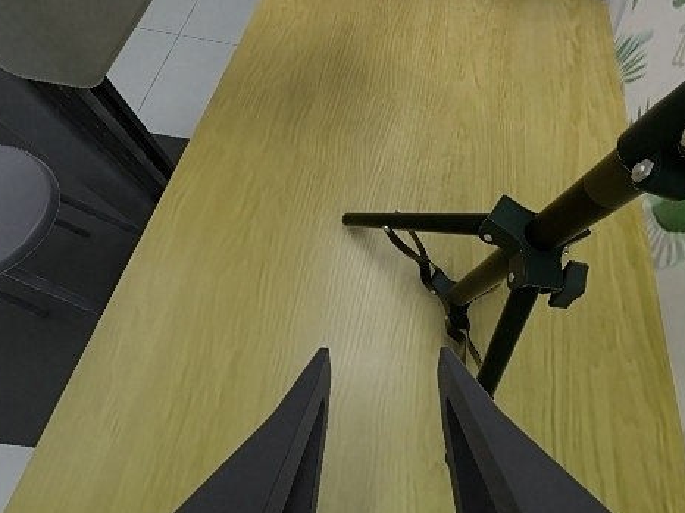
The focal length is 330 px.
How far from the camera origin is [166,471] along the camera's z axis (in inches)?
12.21

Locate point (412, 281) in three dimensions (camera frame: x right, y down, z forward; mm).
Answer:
(82, 27, 366)

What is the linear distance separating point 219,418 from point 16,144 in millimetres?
1566

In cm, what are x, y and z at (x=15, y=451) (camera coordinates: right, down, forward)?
(-84.3, 50.8, 98.7)

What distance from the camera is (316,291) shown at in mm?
364

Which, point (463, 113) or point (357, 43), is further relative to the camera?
point (357, 43)

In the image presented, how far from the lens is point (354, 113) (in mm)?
452

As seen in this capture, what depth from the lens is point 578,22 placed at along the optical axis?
529 millimetres

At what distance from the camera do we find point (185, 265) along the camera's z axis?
376 millimetres

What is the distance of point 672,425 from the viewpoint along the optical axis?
30.8cm

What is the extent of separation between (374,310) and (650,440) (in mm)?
308

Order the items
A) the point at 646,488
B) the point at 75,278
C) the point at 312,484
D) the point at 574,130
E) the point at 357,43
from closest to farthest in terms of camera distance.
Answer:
1. the point at 312,484
2. the point at 646,488
3. the point at 574,130
4. the point at 357,43
5. the point at 75,278

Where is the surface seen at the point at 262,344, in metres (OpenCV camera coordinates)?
(-0.076, 0.087, 0.346)

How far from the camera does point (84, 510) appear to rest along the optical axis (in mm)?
302

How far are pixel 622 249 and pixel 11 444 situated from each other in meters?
1.449

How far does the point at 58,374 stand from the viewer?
3.447ft

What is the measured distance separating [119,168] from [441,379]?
24.83 inches

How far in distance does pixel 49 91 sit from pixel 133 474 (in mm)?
432

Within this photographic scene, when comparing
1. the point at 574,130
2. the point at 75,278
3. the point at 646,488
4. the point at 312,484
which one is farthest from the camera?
the point at 75,278

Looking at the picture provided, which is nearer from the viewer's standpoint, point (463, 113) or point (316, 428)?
point (316, 428)

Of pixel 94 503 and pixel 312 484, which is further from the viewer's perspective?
pixel 94 503

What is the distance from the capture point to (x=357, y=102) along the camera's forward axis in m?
0.459

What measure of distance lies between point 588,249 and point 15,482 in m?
1.399
